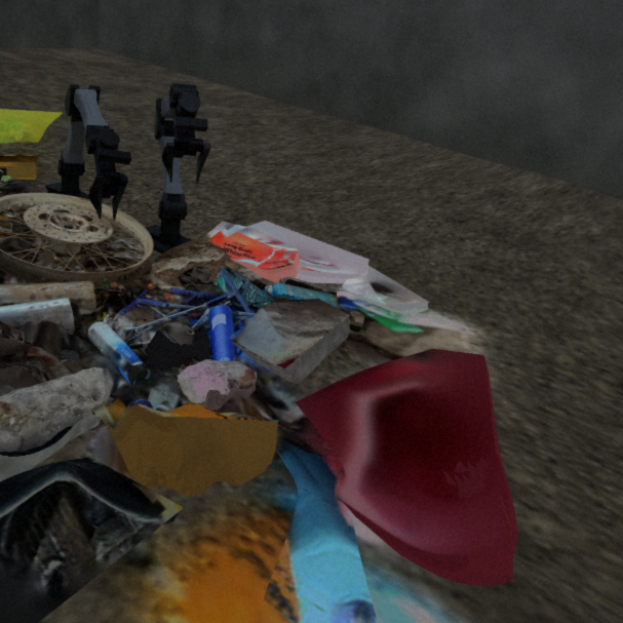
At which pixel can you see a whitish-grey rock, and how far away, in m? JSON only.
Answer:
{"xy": [45, 413], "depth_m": 1.304}

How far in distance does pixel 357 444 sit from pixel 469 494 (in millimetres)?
252

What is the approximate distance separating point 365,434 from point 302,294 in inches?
23.70

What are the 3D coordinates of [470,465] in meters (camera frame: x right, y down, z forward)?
(0.309, 0.299, 1.380)

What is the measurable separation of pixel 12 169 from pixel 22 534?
6.375ft

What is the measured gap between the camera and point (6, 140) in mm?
2805

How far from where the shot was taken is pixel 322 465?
1.425 metres

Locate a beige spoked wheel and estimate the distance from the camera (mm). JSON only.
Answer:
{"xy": [55, 249], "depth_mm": 2014}

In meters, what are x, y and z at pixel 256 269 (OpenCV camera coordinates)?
(-0.160, -0.121, 2.045)

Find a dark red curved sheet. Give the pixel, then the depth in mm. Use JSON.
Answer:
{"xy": [446, 480], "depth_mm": 1402}

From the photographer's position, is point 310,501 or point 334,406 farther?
point 334,406

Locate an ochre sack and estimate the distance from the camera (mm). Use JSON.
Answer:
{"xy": [210, 437], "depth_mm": 1286}

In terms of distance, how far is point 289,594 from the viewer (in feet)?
3.612

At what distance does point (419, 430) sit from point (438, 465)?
0.088m

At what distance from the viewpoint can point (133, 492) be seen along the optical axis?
1.186 meters

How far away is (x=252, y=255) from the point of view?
2.075 m

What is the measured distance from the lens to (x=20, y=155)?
295.3 cm

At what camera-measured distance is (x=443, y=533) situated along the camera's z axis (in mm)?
1202

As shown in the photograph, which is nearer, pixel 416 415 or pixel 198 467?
pixel 198 467

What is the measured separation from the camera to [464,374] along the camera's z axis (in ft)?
5.370

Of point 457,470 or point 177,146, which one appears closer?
point 457,470
